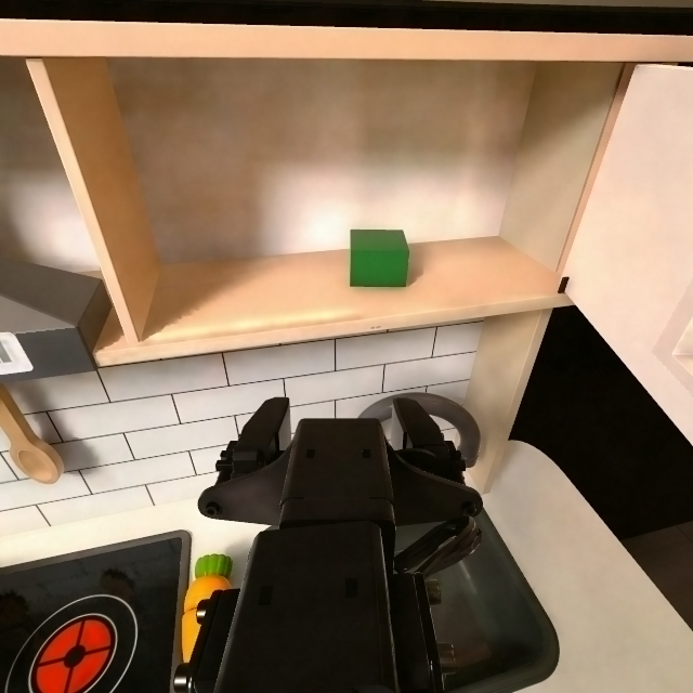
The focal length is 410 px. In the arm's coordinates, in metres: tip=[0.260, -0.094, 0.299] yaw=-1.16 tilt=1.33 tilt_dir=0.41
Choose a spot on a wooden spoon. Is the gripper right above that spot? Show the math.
Wooden spoon: pixel (20, 435)
Where the gripper would land: (341, 652)
Error right in the image ≈ -0.250 m
Error up in the image ≈ 0.072 m
Image right, in the arm's axes = (cos(yaw), sin(yaw)) = (cos(-1.16), sin(-1.16)) = (0.399, -0.917)
Image up, in the arm's axes = (-sin(yaw), cos(yaw)) = (0.917, 0.399)
Move = error right · image right + error up · image up = -0.250 · (0.399, -0.917) + 0.072 · (0.917, 0.399) = (-0.034, 0.258) m
New position = tip + move = (0.260, -0.094) + (-0.034, 0.258) = (0.226, 0.164) m
Length of the move = √((-0.034)² + 0.258²) = 0.260 m
Lined up (within 0.02 m)? 0.260 ≥ 0.02, so no
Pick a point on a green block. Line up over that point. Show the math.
Green block: pixel (377, 248)
Where the gripper would land: (341, 652)
Error right in the image ≈ 0.022 m
Error up in the image ≈ 0.100 m
Image right, in the arm's axes = (cos(yaw), sin(yaw)) = (cos(-1.16), sin(-1.16)) = (0.399, -0.917)
Image up, in the arm's axes = (-sin(yaw), cos(yaw)) = (0.917, 0.399)
Move = error right · image right + error up · image up = 0.022 · (0.399, -0.917) + 0.100 · (0.917, 0.399) = (0.100, 0.020) m
New position = tip + move = (0.260, -0.094) + (0.100, 0.020) = (0.360, -0.074) m
Length of the move = √(0.100² + 0.020²) = 0.102 m
Lined up before the move (within 0.02 m)? 0.102 ≥ 0.02, so no
